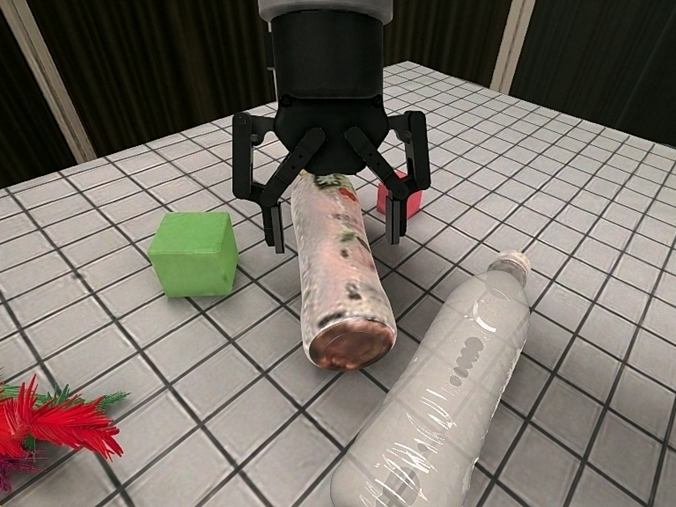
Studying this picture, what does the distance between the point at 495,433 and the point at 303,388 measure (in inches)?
5.10

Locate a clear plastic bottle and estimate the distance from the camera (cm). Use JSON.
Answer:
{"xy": [459, 345], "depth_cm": 22.2}

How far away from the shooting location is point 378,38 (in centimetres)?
25.2

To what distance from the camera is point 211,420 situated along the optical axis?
253mm

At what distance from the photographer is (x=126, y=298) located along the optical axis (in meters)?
0.328

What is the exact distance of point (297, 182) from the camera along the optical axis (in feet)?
1.190

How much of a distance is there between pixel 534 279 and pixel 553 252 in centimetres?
5.1

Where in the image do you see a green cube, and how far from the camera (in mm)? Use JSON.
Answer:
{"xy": [187, 264], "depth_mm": 304}

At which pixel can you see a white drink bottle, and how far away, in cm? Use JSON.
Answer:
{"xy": [353, 308], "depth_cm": 23.8}

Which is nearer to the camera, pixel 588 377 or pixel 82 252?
pixel 588 377

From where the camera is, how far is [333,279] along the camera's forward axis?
259 mm

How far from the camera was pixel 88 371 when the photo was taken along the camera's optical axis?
11.05 inches

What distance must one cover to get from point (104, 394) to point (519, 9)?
114.5 centimetres

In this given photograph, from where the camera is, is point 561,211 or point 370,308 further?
point 561,211

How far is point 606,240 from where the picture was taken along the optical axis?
0.383 meters

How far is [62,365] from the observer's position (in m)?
0.284

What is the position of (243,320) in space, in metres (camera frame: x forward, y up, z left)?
(0.310, -0.052, 0.071)

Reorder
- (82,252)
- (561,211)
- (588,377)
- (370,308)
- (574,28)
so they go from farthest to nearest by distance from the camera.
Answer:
(574,28)
(561,211)
(82,252)
(588,377)
(370,308)

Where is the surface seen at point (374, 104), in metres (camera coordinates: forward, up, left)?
(0.277, 0.107, -0.027)

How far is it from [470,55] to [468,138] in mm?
604
